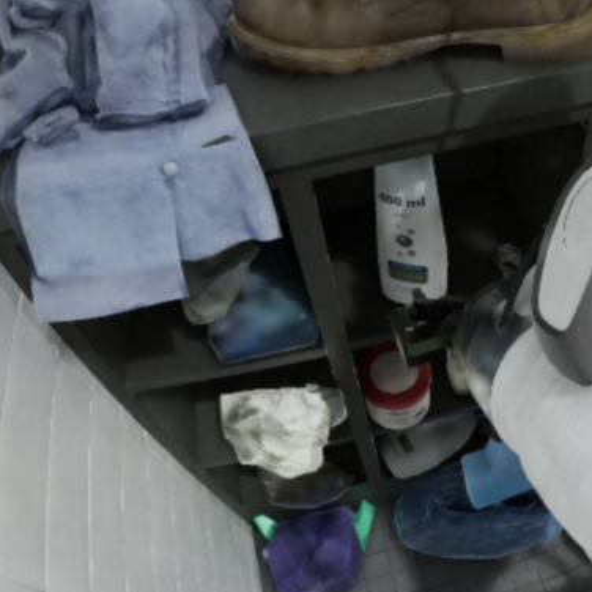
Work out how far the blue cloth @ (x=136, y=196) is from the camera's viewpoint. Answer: From the viewpoint of this photo, the blue cloth @ (x=136, y=196) is 0.392 m away.
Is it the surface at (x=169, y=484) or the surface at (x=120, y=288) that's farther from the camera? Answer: Between the surface at (x=169, y=484) and the surface at (x=120, y=288), the one lying at greater depth is the surface at (x=169, y=484).
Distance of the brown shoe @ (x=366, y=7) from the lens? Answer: The estimated depth of the brown shoe @ (x=366, y=7) from the camera is 0.370 m.
